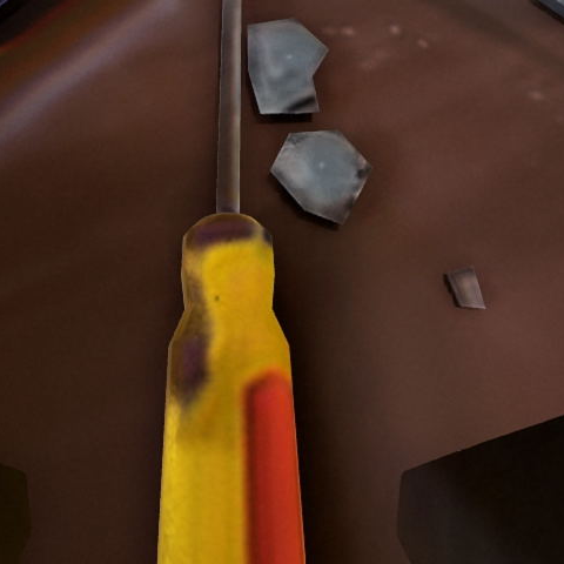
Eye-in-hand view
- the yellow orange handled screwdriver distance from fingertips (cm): 0.9
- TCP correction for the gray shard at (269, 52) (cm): 1.6 right and 9.1 up
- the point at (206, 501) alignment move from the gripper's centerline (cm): 0.1 left and 0.6 down
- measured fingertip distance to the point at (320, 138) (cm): 9.8
